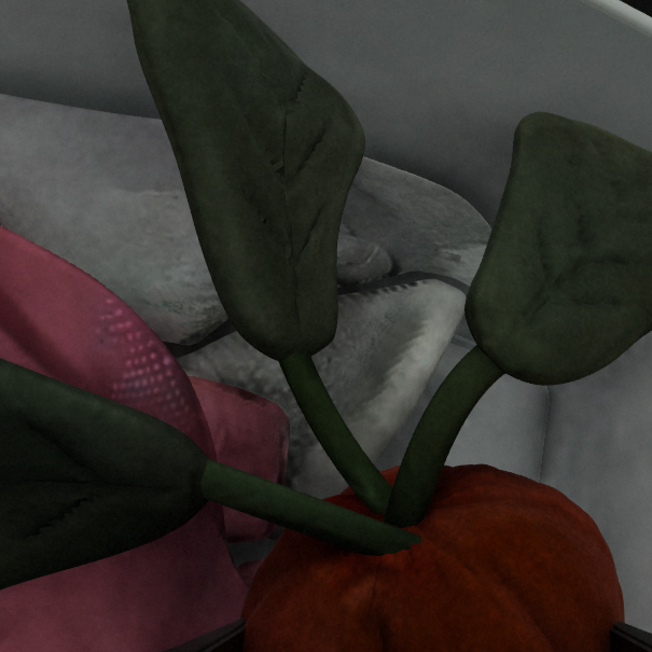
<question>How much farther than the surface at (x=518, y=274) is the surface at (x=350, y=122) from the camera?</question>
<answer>About 4.0 cm further away.</answer>
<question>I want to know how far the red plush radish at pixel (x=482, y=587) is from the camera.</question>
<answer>About 12.4 cm from the camera.</answer>
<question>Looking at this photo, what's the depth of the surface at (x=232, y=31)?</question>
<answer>15.0 cm.</answer>
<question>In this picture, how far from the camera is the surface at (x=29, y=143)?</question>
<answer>Looks like 24.3 cm.</answer>
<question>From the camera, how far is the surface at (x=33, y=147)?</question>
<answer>Around 24.2 cm.</answer>
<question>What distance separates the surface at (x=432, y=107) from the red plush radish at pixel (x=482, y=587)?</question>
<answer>Close to 14.8 cm.</answer>
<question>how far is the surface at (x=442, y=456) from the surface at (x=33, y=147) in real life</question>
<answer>~17.3 cm</answer>
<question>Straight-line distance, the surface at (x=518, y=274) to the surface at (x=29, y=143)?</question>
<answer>roughly 17.0 cm</answer>
